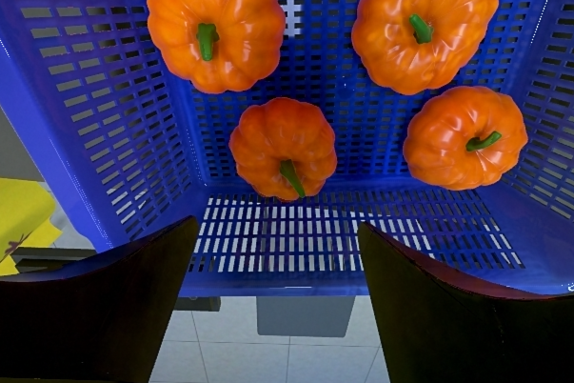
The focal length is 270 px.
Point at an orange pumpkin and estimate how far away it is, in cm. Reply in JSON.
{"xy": [292, 133], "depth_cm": 18.8}
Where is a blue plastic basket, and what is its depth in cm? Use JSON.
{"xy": [547, 237], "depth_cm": 20.5}
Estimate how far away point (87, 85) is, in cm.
14.6
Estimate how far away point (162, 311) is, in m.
0.112
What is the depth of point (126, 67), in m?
0.168
